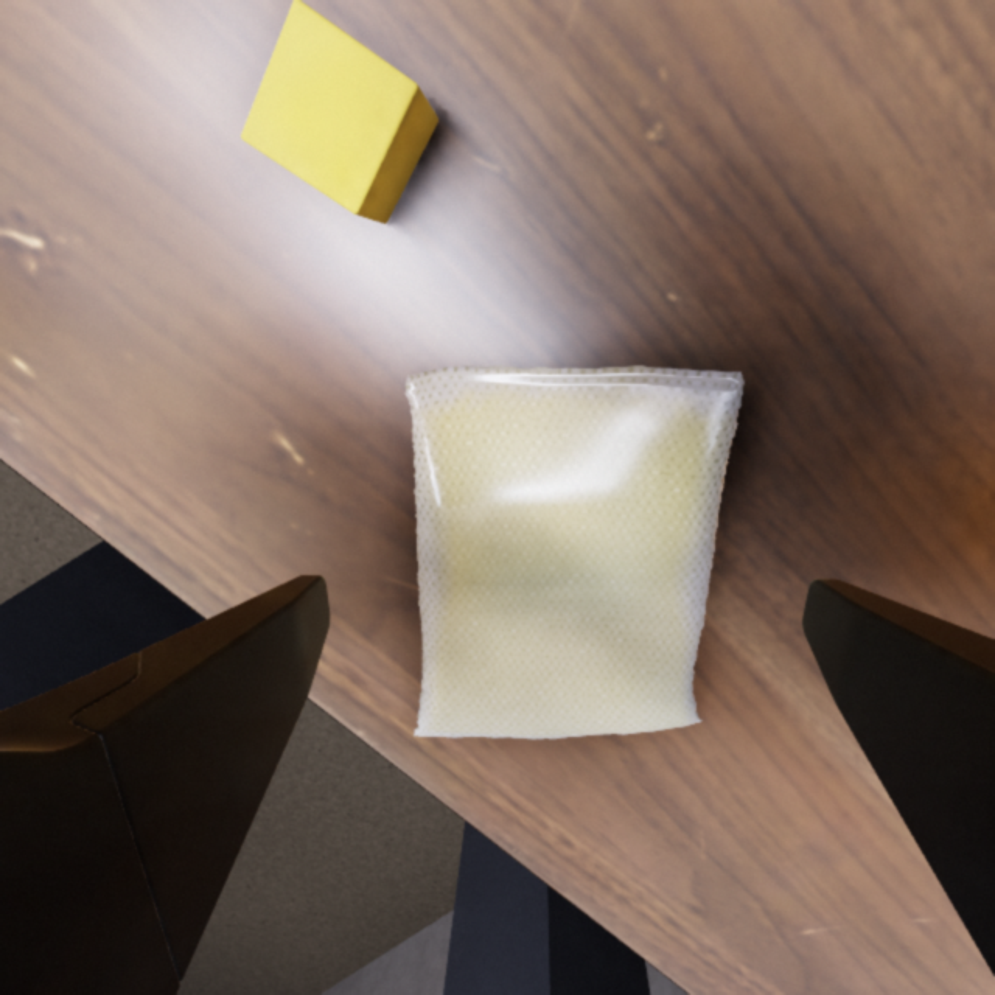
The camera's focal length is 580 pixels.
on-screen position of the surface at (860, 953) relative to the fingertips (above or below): Below
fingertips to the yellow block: Left 4.4 centimetres, then up 7.9 centimetres, then forward 2.8 centimetres
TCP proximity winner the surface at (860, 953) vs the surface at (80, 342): The surface at (80, 342)
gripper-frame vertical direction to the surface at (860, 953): Down
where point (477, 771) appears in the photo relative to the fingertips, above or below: Below
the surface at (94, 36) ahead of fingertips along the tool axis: 5.5 centimetres
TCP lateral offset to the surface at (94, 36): Left 10.0 centimetres
